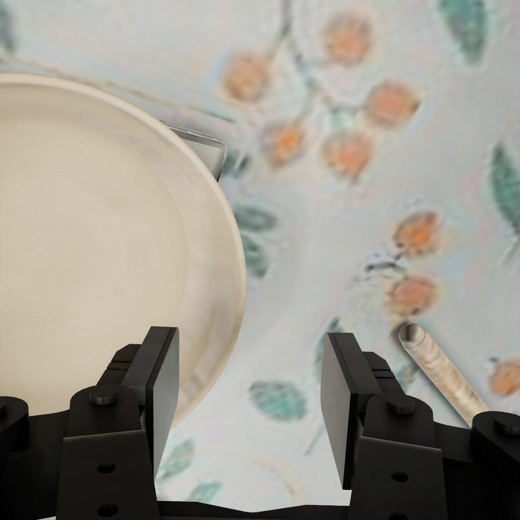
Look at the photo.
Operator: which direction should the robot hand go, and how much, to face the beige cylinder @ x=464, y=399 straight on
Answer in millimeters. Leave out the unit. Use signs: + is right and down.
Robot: (102, 70)
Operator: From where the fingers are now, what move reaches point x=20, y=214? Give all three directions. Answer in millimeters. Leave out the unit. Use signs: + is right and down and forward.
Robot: (-79, -30, 61)
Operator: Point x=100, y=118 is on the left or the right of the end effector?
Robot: left
